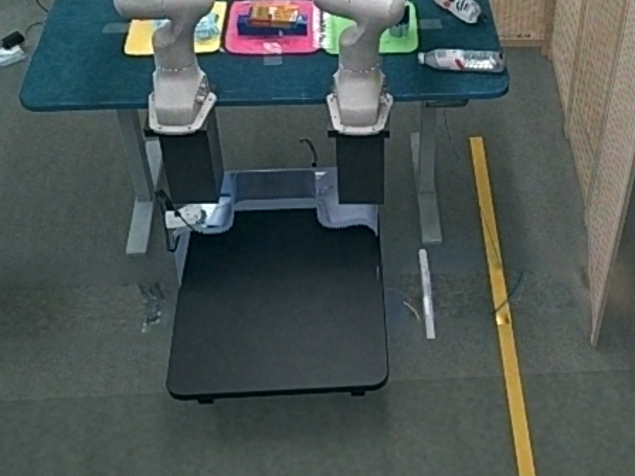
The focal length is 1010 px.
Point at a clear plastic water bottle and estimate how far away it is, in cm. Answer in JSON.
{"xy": [448, 55], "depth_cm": 297.8}
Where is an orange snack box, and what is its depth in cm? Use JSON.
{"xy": [265, 17], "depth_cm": 305.6}
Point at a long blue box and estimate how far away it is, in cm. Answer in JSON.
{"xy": [250, 31], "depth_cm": 309.9}
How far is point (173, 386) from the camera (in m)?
2.80
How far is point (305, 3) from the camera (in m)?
3.25
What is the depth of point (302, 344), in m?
2.92
